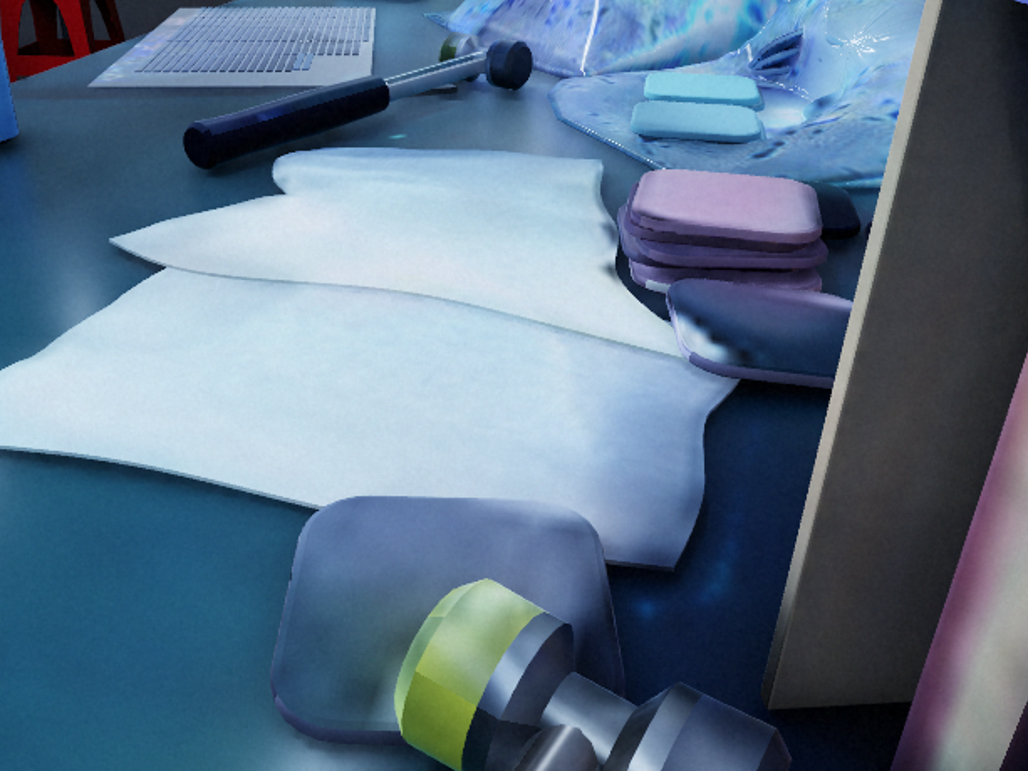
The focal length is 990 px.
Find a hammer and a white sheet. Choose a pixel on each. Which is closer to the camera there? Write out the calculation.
Hammer: at (465, 54), depth ≈ 62.5 cm
White sheet: at (512, 388), depth ≈ 28.5 cm
Comparison: 28.5 < 62.5
Answer: white sheet
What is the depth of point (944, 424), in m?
0.153
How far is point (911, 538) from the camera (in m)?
0.164
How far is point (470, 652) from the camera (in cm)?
15.2
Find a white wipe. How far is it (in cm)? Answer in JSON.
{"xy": [451, 205], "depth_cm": 41.4}
